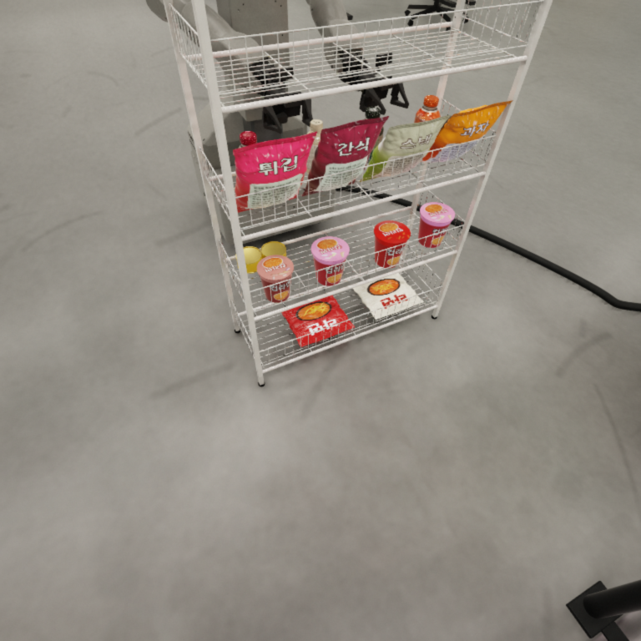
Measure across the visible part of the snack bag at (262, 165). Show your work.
Physical size ~ 15.2 cm
Edge pixels: (235, 172), (309, 155)
Apparent size = sqrt((309 - 235)**2 + (172 - 155)**2) = 76 px
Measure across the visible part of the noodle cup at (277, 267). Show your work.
Physical size ~ 9.5 cm
Edge pixels: (258, 273), (292, 263)
Apparent size = sqrt((292 - 258)**2 + (273 - 263)**2) = 35 px
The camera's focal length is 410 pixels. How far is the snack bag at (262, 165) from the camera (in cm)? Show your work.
Depth = focal length * physical size / apparent size = 410 * 15.2 / 76 = 82.0 cm
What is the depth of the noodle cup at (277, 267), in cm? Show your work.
Depth = focal length * physical size / apparent size = 410 * 9.5 / 35 = 111.3 cm
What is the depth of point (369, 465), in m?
1.163
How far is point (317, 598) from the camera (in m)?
0.956
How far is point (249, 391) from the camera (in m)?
1.315
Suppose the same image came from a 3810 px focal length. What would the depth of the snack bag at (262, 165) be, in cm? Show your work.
Depth = focal length * physical size / apparent size = 3810 * 15.2 / 76 = 762.0 cm
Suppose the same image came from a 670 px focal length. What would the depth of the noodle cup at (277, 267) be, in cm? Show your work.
Depth = focal length * physical size / apparent size = 670 * 9.5 / 35 = 181.9 cm
